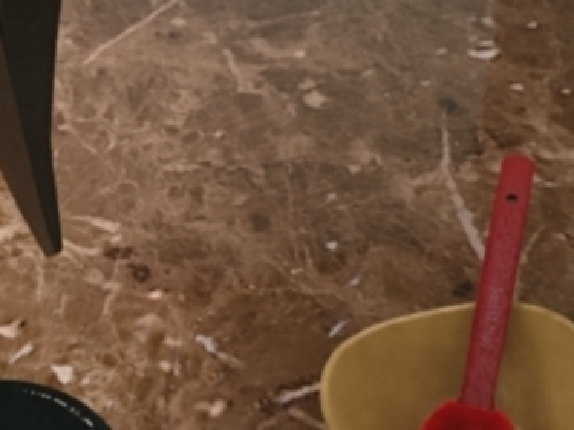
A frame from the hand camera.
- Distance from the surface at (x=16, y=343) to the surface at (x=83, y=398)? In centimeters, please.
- ~4.3 cm
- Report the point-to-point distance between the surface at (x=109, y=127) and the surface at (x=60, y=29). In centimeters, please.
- Around 10.6 cm, point to point.
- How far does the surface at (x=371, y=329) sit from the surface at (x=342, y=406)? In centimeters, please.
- Around 2.8 cm, point to point.
